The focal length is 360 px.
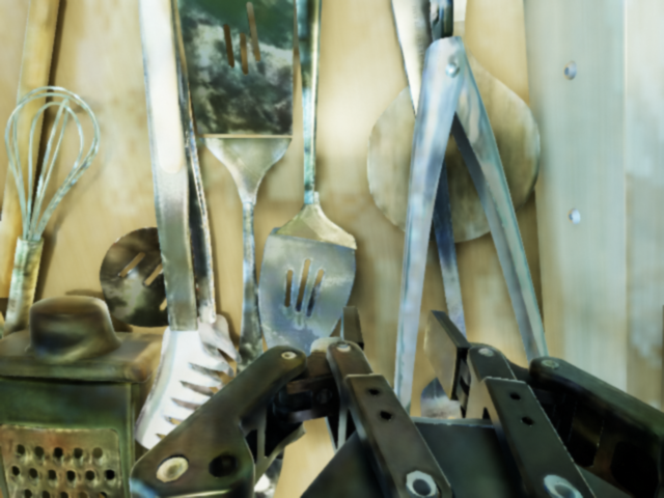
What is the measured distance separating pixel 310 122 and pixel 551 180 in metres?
0.143

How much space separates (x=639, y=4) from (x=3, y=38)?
31.3cm

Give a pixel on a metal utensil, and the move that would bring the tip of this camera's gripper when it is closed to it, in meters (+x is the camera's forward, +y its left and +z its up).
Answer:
(305, 228), offset (0.060, 0.044, 0.050)

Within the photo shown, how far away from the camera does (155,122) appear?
7.18 inches

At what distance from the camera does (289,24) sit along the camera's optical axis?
17.3 cm

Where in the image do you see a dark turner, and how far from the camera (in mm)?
[237,102], 201 mm

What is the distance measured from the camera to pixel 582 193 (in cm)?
18.2

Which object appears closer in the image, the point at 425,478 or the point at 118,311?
the point at 425,478

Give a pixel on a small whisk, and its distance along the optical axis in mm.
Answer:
(28,261), 215 mm

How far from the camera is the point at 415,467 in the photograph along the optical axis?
0.222 feet

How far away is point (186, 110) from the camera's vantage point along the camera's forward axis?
0.615ft

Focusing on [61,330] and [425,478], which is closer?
[425,478]

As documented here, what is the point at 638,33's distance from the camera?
5.53 inches

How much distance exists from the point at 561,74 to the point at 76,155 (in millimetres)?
277

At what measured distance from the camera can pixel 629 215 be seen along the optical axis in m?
0.158

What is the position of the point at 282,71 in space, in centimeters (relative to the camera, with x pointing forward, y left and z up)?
(18.9, 2.6, 9.5)

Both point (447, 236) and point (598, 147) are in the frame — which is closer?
point (598, 147)

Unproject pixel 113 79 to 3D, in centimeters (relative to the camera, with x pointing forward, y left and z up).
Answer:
(20.7, 12.7, 9.9)

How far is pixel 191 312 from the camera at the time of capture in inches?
7.86

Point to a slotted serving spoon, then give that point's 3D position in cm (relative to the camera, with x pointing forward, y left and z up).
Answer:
(145,301), at (23.9, 12.5, -3.5)

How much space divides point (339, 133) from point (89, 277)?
0.188 metres
